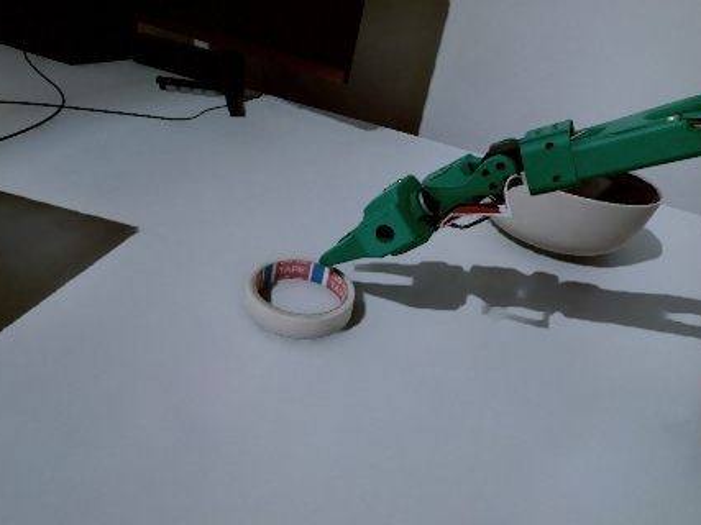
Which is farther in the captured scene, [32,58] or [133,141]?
[32,58]

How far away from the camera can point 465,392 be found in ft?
1.157

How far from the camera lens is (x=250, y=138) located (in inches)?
29.53

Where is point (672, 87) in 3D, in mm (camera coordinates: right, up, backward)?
(534, 291, -814)

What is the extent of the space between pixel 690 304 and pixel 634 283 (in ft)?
0.182

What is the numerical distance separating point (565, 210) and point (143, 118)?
2.069 ft

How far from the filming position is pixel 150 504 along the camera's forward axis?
0.242m

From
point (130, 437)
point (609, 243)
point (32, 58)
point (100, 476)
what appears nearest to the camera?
point (100, 476)

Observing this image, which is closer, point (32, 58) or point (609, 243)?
point (609, 243)

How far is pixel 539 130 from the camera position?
0.318 m

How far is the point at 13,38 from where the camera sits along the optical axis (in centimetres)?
97.8

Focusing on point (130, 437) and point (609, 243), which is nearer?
point (130, 437)

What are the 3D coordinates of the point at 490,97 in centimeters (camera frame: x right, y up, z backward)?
(27.6, 32.7, -95.4)

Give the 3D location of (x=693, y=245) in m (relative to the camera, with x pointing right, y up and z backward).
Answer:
(0.471, 0.024, -0.674)

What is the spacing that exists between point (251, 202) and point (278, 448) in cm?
33.8

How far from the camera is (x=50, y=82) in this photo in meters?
0.827

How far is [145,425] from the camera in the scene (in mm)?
280

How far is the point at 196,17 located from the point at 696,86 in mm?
880

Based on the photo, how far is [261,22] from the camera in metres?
0.819

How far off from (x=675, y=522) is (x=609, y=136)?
0.232 meters

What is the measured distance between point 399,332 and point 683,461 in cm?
21.2

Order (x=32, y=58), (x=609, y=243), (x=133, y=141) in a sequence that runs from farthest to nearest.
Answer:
(x=32, y=58), (x=133, y=141), (x=609, y=243)

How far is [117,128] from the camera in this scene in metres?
0.691
